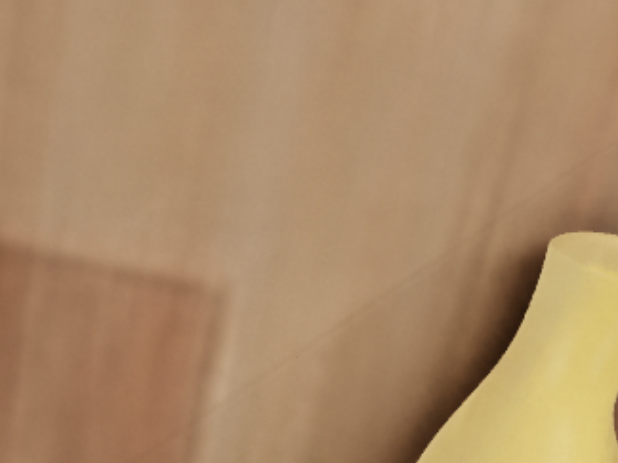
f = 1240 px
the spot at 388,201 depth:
96mm
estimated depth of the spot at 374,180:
96mm
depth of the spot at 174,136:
96mm
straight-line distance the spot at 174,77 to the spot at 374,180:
17mm
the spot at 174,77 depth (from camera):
94mm
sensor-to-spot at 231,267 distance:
99mm
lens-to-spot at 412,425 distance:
103mm
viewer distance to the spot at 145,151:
97mm
